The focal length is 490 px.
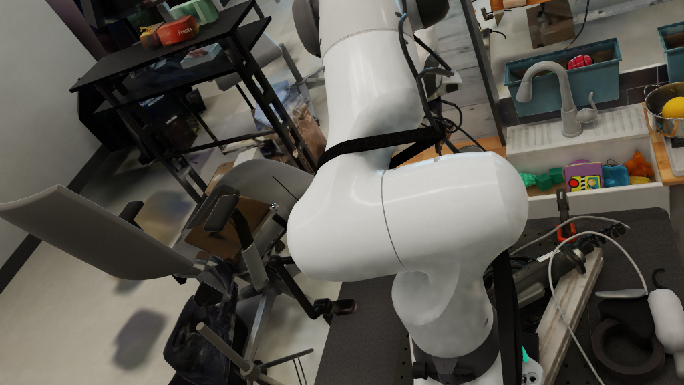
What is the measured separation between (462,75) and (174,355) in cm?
117.1

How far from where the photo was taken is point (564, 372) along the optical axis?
71.5 cm

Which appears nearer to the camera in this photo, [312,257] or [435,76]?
[312,257]

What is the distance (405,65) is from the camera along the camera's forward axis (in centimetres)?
51.4

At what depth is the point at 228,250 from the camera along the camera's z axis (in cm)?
160.1

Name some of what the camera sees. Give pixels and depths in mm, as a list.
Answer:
- orange plush toy (637, 162): 1166 mm
- faucet (567, 103): 1188 mm
- tape roll (613, 329): 717 mm

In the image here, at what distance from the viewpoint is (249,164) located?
1.96m

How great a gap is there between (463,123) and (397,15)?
2.858ft

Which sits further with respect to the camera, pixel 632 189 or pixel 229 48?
pixel 229 48

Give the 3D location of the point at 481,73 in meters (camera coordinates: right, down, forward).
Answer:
(0.341, -0.291, 1.196)

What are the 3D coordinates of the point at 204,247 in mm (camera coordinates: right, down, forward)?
(-468, 188, 1671)

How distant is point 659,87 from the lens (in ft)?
3.61

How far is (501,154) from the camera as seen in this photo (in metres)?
1.31

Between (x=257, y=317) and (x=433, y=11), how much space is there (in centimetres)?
151.1

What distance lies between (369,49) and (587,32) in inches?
96.42

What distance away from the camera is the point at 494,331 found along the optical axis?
610 millimetres

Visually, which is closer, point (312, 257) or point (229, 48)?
point (312, 257)

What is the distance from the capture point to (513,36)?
2.79 meters
